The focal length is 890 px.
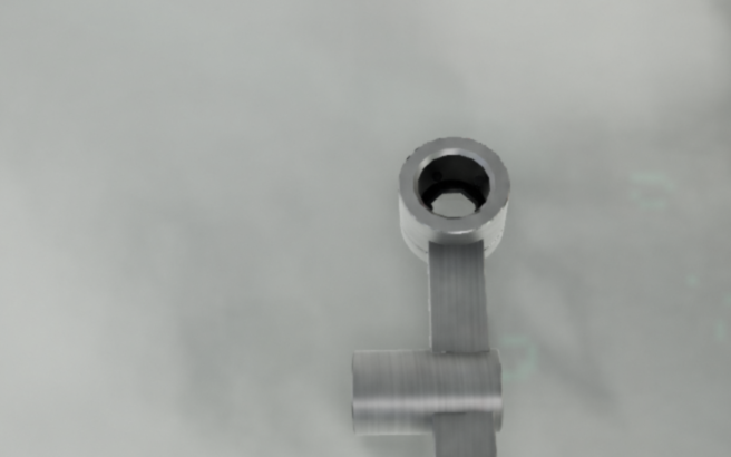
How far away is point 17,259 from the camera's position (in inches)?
9.73

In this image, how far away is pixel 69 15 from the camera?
0.907 ft

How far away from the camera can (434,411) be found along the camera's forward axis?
0.174 m

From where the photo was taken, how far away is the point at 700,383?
0.748 ft

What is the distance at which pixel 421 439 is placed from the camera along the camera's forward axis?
22.5cm

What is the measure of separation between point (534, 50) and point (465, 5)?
0.026 m

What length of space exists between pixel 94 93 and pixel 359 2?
0.084m

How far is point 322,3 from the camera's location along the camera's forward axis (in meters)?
0.275

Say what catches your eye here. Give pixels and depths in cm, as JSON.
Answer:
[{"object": "lever", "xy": [409, 401], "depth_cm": 17.4}]

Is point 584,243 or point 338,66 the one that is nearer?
point 584,243

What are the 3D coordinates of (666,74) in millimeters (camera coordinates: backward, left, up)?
(-262, -89, 46)

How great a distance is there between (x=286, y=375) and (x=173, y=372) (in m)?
0.030

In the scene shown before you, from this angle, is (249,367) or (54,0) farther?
(54,0)

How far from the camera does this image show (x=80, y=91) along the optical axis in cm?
26.6

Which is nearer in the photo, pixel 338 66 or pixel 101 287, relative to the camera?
pixel 101 287

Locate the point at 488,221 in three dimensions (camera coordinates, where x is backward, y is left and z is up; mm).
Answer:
(-186, -26, 2)

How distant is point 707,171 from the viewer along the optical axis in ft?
0.821

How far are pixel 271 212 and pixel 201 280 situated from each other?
27 millimetres
